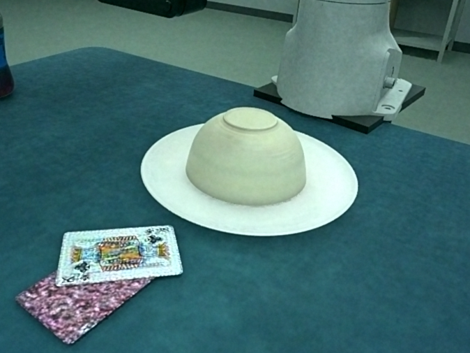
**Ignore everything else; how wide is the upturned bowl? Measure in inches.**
4.2 inches

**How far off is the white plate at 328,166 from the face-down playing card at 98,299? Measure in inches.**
10.1 inches

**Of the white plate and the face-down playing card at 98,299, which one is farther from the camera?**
the white plate

